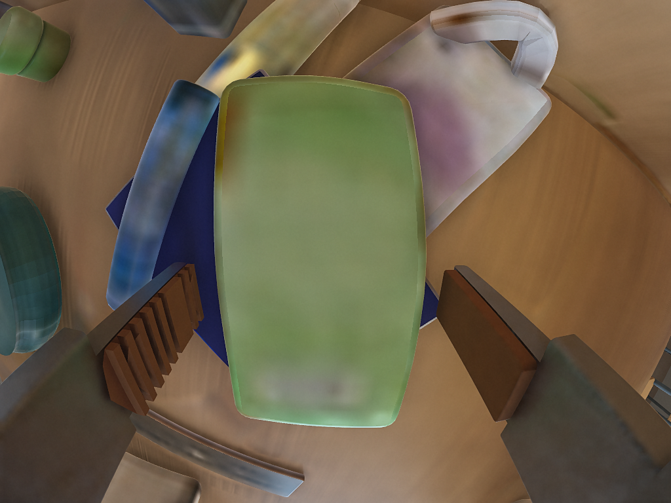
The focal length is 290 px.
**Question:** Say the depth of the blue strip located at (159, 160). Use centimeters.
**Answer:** 6.2

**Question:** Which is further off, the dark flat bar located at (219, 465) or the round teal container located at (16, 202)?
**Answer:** dark flat bar

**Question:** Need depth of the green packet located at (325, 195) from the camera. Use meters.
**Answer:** 0.062

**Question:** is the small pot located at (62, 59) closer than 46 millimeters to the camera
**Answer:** no

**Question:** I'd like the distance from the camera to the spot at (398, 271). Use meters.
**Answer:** 0.067

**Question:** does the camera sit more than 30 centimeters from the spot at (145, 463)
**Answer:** no

